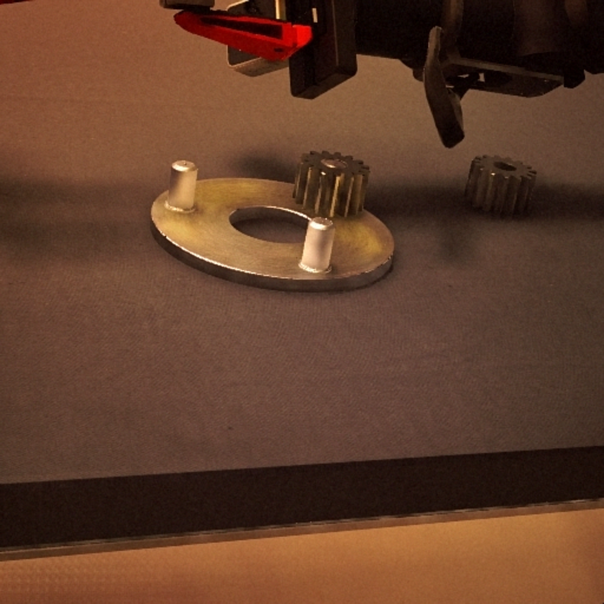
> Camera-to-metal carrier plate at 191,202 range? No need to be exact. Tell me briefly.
Maybe 26 in.
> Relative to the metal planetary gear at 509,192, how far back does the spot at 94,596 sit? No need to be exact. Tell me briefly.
Roughly 37 in.
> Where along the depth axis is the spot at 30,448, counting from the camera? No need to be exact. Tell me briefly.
Looks like 18 in.
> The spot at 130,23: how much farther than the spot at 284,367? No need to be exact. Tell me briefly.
Depth difference is 20 in.
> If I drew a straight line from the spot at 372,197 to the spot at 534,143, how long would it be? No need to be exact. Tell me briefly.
Roughly 9 in.
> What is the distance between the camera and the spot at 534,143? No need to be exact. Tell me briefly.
Somewhere near 36 in.
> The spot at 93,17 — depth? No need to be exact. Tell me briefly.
41 in, roughly.
